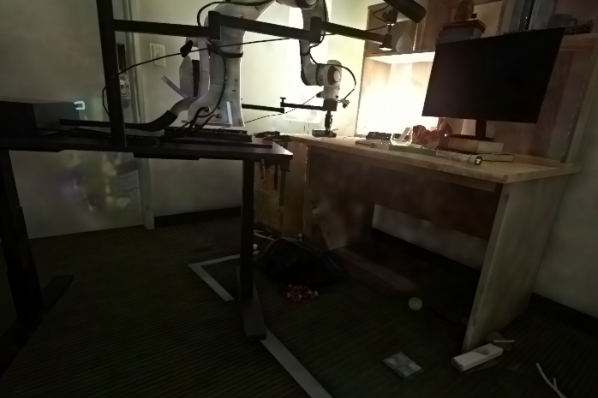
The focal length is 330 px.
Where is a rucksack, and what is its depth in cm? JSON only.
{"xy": [294, 263], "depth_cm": 182.6}
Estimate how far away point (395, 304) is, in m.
1.712
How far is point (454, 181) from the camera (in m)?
1.319
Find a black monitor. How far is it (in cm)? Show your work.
Pixel: (483, 73)
Endpoints: (425, 97), (549, 80)
Apparent size = √((549 − 425)² + (97 − 80)²) = 125 px
Physical size ≈ 52.9 cm
Distance from the camera = focal length × physical size ÷ apparent size = 330 × 52.9 ÷ 125 = 139.7 cm
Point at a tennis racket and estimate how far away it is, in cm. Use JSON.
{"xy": [426, 151], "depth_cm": 133.2}
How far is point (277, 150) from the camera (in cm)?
115.8
